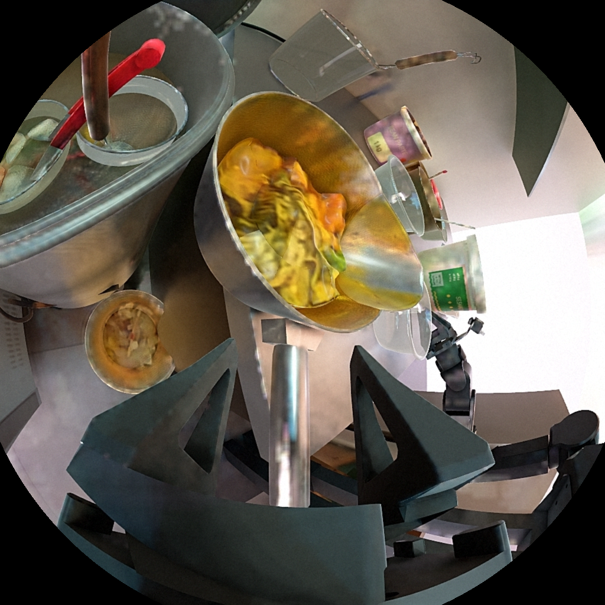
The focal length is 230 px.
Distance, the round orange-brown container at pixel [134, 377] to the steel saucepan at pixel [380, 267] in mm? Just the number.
744

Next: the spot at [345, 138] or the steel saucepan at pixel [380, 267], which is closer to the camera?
spot at [345, 138]

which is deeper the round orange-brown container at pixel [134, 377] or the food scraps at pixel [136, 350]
food scraps

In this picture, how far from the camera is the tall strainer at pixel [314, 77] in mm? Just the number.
243

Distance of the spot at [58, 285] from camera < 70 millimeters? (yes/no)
no

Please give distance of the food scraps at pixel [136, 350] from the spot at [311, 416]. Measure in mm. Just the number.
726

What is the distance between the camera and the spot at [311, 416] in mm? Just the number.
249

